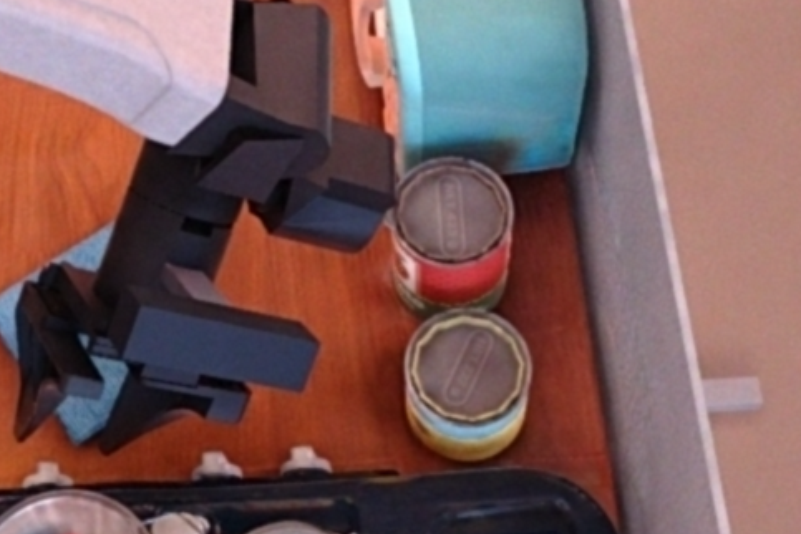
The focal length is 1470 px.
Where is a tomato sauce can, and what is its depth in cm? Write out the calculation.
Location: (430, 297)
Opposite edges: (393, 274), (505, 278)
Apparent span = sqrt((505 - 393)**2 + (278 - 274)**2) = 112 px
Physical span ~ 6.3 cm
Distance = focal length * physical span / apparent span = 1470 * 6.3 / 112 = 82.7 cm
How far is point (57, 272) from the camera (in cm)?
74.6
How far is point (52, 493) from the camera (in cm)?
72.8
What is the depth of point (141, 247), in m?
0.703
